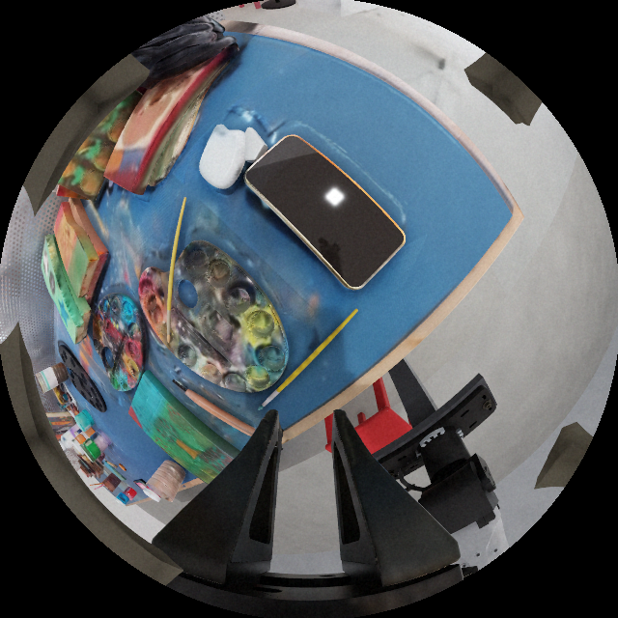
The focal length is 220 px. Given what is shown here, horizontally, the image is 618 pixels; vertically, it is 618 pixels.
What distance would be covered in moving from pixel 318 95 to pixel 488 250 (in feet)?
0.831

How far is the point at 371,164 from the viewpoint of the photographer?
0.552 ft

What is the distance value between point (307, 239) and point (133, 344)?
0.293 m

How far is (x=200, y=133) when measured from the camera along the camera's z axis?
0.558 feet

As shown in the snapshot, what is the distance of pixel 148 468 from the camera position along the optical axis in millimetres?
372

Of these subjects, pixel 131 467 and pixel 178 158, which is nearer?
pixel 178 158

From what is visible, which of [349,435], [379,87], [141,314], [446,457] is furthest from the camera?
[141,314]

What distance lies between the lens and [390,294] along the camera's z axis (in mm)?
198

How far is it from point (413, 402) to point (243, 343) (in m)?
0.291

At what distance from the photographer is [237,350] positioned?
0.218 m

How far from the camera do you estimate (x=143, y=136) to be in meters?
0.142

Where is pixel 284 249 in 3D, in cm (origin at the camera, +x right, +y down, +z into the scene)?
(-2.3, -5.6, 19.7)

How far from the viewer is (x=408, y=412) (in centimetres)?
30.2

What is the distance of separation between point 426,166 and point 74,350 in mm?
744

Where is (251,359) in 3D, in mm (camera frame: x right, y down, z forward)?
(-61, 54, 219)

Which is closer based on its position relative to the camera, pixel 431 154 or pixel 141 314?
pixel 431 154

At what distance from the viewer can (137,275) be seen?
0.725ft

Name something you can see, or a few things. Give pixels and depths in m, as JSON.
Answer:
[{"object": "yellow handled paintbrush", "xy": [275, 392], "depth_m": 0.231}, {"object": "colourful paint palette", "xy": [126, 320], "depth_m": 0.228}, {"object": "phone", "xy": [339, 223], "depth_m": 0.175}, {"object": "red edged board", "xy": [124, 162], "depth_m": 0.151}, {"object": "green rectangular block", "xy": [185, 450], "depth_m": 0.272}, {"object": "dirty paint palette", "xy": [230, 317], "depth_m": 0.209}]
